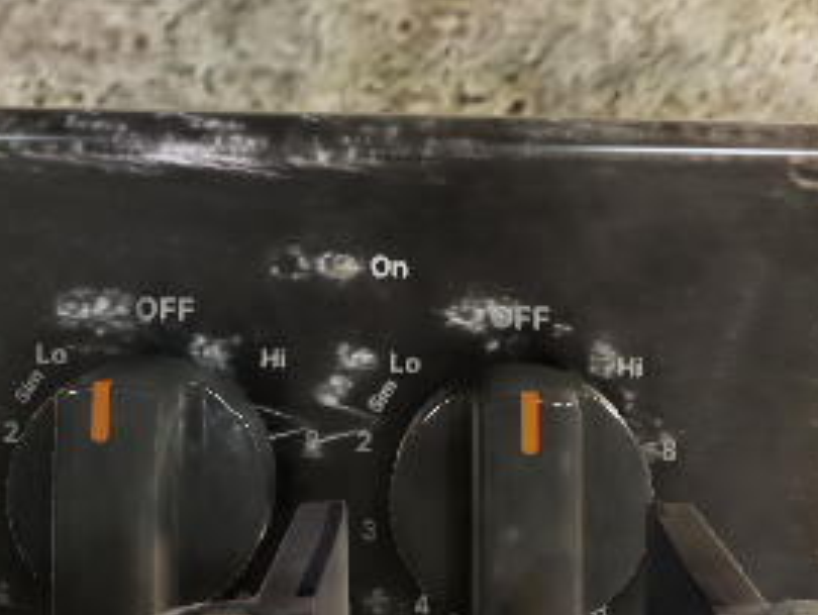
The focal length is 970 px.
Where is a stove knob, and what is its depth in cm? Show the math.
Location: (159, 507)
Edge pixels: (27, 564), (258, 415)
Span in the image = sqrt((258 - 27)^2 + (564 - 415)^2) = 275 px
Real span: about 5.1 cm
Depth = focal length * real span / span in the image = 970 * 5.1 / 275 = 18.0 cm
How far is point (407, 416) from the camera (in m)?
0.199
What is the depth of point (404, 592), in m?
0.199
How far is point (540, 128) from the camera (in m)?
0.200
